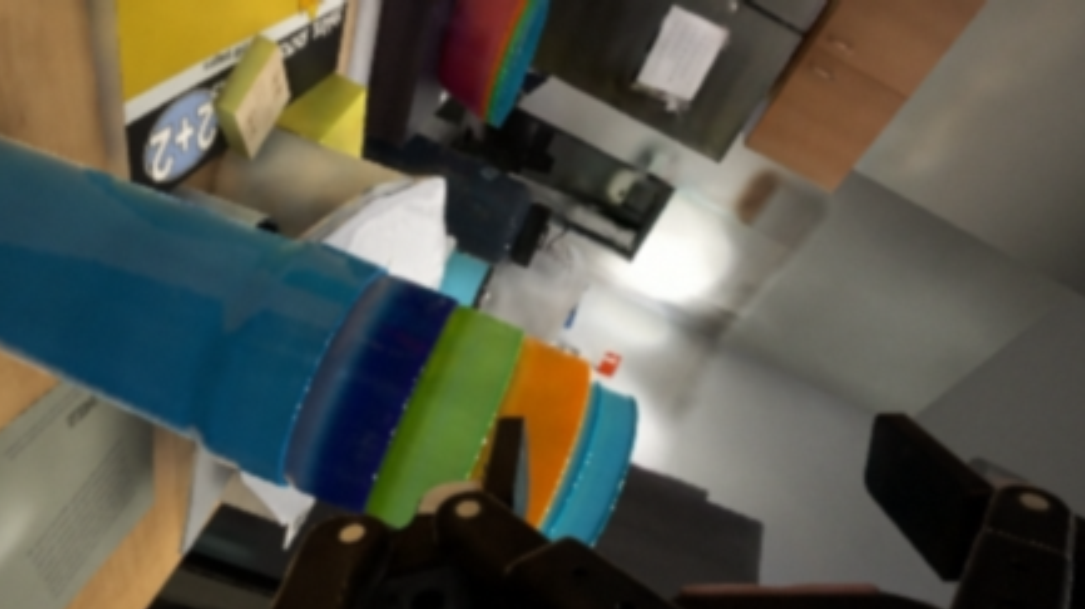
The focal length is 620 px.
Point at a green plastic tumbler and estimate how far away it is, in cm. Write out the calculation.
Location: (434, 429)
Endpoints: (406, 405), (485, 439)
Apparent size = √((485 − 406)² + (439 − 405)²) = 86 px
Real size ≈ 2.7 cm
Distance = focal length × real size ÷ apparent size = 620 × 2.7 ÷ 86 = 19.5 cm
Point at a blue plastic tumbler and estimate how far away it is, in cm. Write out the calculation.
Location: (131, 294)
Endpoints: (85, 390), (164, 193)
Apparent size = √((164 − 85)² + (390 − 193)²) = 212 px
Real size ≈ 6.9 cm
Distance = focal length × real size ÷ apparent size = 620 × 6.9 ÷ 212 = 20.2 cm
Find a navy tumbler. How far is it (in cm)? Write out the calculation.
Location: (337, 452)
Endpoints: (315, 498), (411, 280)
Apparent size = √((411 − 315)² + (498 − 280)²) = 238 px
Real size ≈ 8.1 cm
Distance = focal length × real size ÷ apparent size = 620 × 8.1 ÷ 238 = 21.1 cm
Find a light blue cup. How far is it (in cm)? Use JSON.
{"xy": [617, 434], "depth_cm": 22.7}
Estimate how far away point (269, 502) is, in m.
0.47
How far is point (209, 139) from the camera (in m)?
0.34
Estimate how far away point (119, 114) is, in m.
0.27
